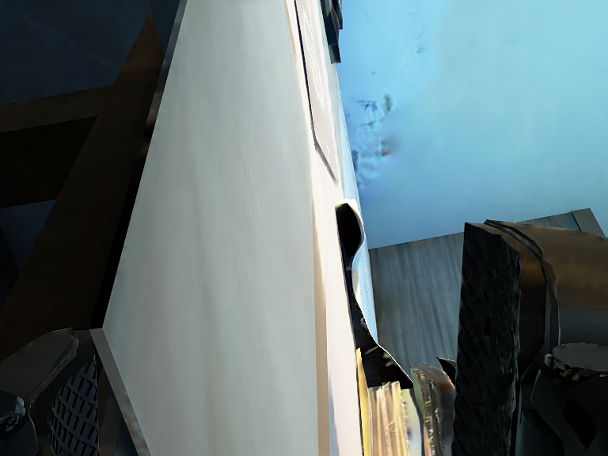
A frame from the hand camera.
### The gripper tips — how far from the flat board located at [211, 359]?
11.8 cm.

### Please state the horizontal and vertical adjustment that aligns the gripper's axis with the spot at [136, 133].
Left: 7.1 cm; down: 2.9 cm.

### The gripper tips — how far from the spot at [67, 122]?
44.1 cm.

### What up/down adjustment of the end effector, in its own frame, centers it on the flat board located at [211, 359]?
Down: 4.5 cm.

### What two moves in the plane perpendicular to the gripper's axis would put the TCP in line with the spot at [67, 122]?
Left: 11.7 cm; down: 2.9 cm.

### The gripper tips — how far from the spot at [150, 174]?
8.9 cm.

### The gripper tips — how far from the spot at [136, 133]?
39.1 cm.

